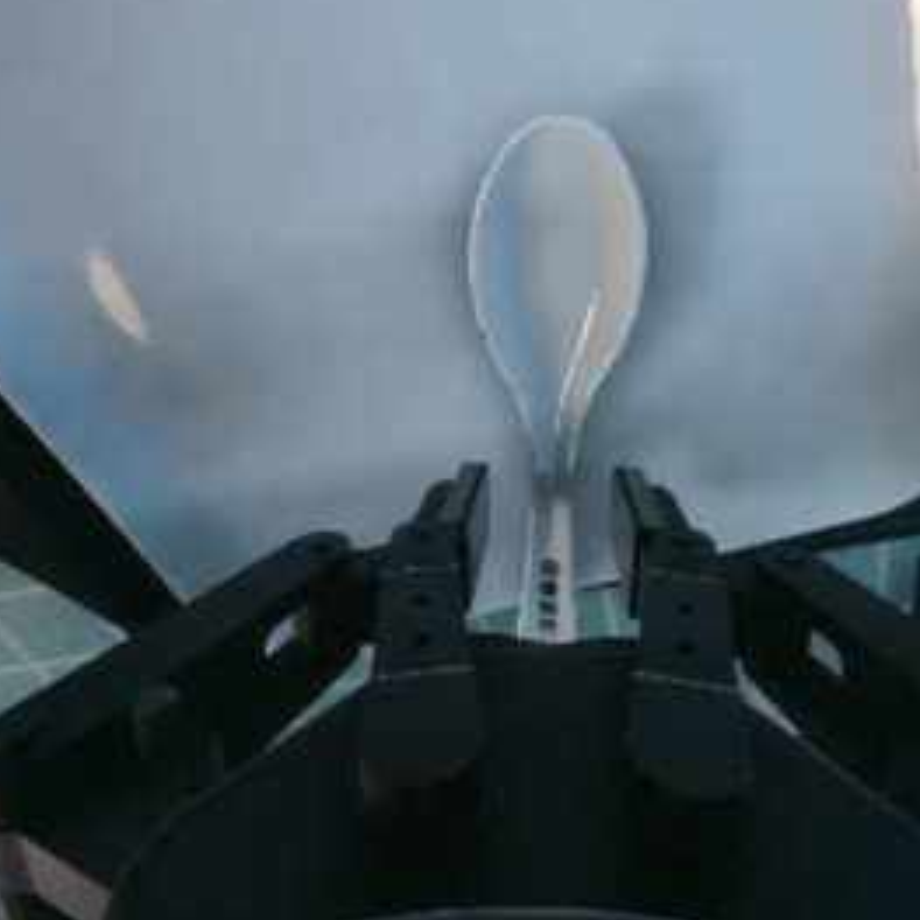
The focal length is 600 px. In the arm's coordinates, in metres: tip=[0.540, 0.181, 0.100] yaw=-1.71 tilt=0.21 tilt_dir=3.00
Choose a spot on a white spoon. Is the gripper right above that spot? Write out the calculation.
White spoon: pixel (582, 299)
Going straight down, the gripper lands at: (551, 470)
Gap right in the picture ~ 0.006 m
Gap up in the picture ~ 0.048 m
Picture right, in the arm's axes = (cos(yaw), sin(yaw)) = (cos(-1.71), sin(-1.71)) = (-0.139, -0.990)
Picture up, in the arm's axes = (-sin(yaw), cos(yaw)) = (0.990, -0.139)
Move = gap right * picture right + gap up * picture up = 0.006 * (-0.139, -0.990) + 0.048 * (0.990, -0.139) = (0.047, -0.013) m
New position = tip + move = (0.540, 0.181) + (0.047, -0.013) = (0.587, 0.168) m
Length of the move = sqrt(0.047**2 + (-0.013)**2) = 0.049 m
Lined up (within 0.02 m)? 0.049 >= 0.02, so no
